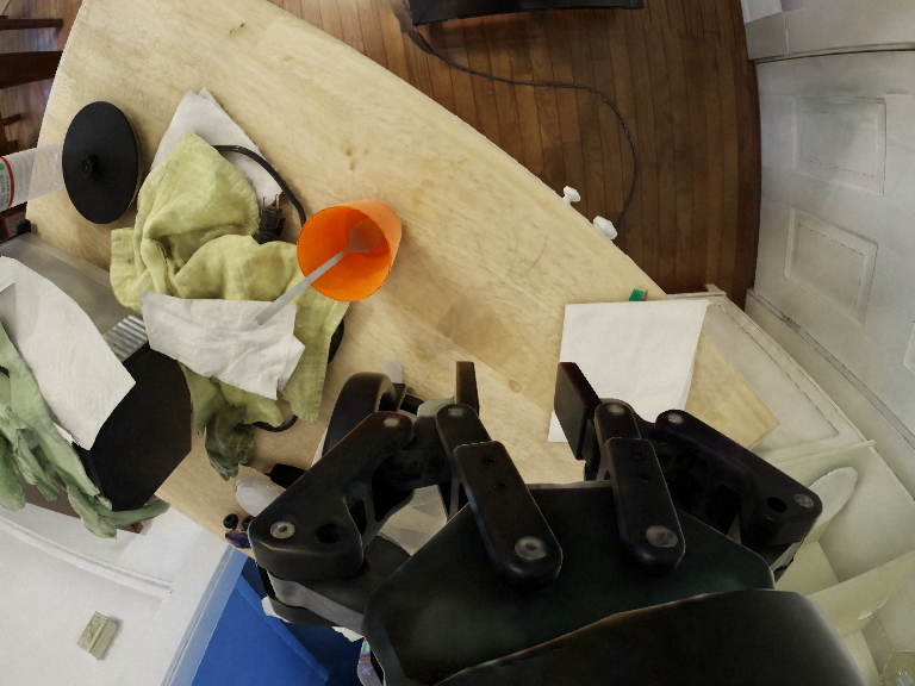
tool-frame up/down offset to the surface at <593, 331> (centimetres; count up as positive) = -6.3
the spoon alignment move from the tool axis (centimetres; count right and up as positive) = -9.4, +3.6
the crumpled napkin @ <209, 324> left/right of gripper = left
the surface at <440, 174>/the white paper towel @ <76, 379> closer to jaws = surface at <440, 174>
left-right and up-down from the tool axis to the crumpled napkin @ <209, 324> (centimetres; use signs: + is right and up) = -24.1, -3.5
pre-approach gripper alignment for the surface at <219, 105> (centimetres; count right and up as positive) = -24.5, +16.9
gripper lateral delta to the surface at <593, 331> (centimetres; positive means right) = +11.9
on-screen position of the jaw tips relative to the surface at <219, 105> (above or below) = below
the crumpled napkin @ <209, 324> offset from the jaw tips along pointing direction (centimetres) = 18.6
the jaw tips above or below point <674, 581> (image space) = above
